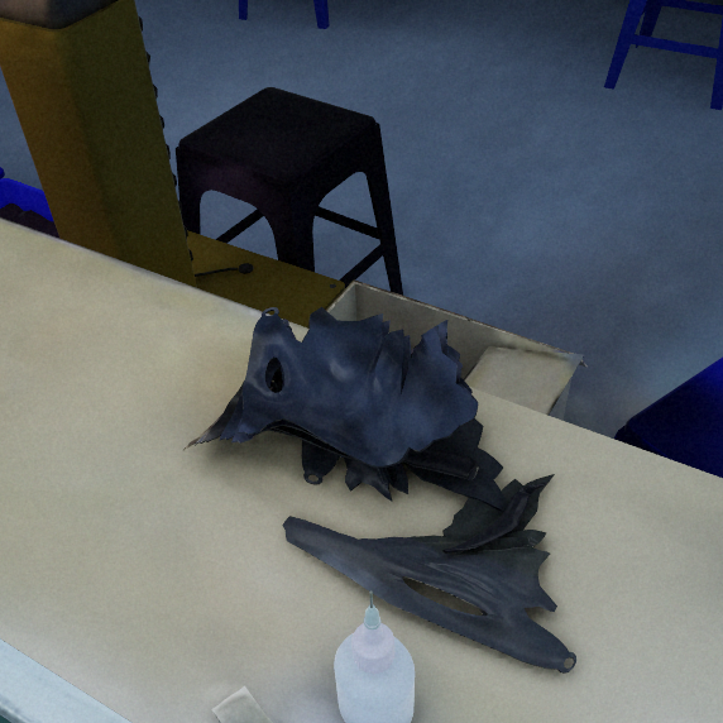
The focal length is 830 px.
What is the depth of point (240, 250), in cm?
155.5
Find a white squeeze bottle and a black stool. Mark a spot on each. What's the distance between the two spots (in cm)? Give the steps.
White squeeze bottle: pixel (370, 662), depth ≈ 40.6 cm
Black stool: pixel (285, 161), depth ≈ 148.3 cm
Difference across the image ≈ 57.3 cm
Depth difference = 148.3 − 40.6 = 107.7 cm
Distance = √(difference across the image² + depth difference²) = √(57.3² + 107.7²) = 122.0 cm
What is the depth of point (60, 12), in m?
0.98
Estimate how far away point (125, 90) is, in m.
1.10
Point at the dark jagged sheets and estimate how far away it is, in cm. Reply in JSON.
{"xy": [365, 412], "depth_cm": 54.8}
